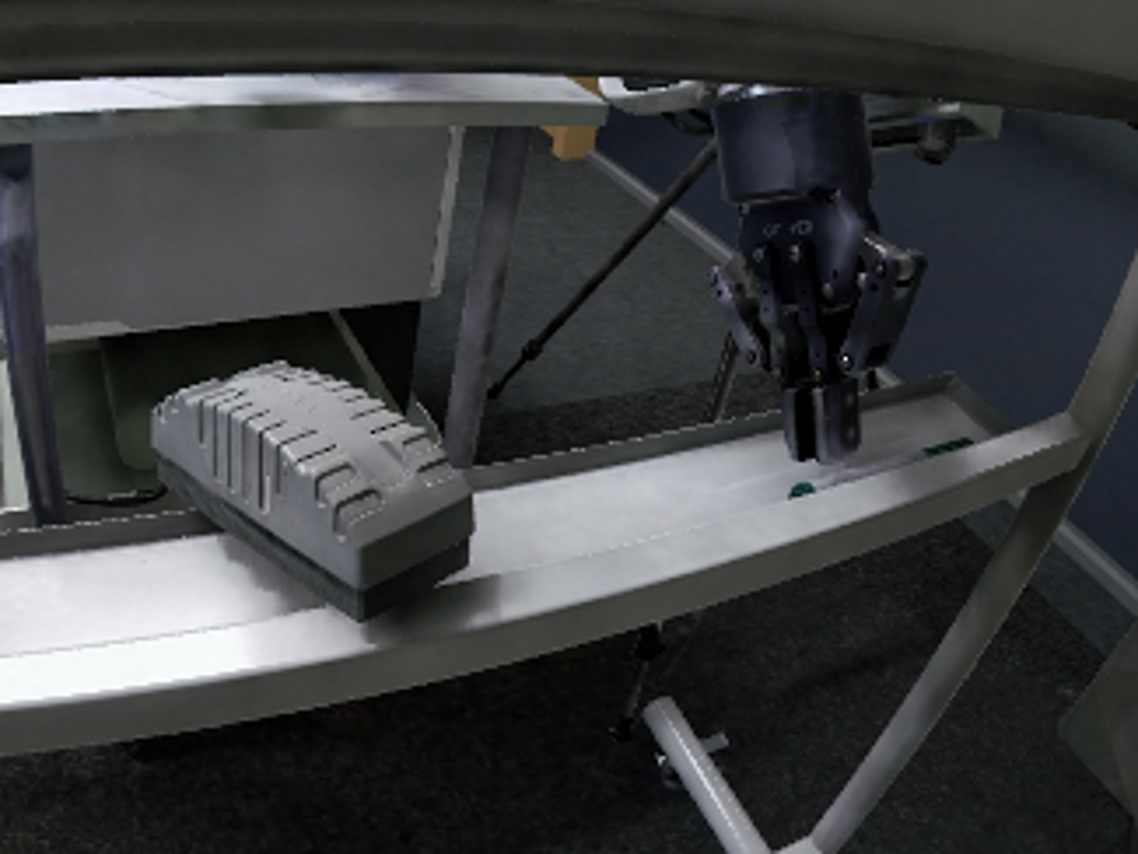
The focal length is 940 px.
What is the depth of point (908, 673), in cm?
116.1
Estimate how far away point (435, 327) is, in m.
1.863
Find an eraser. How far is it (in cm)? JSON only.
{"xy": [281, 470], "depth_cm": 31.6}
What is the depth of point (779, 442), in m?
0.478
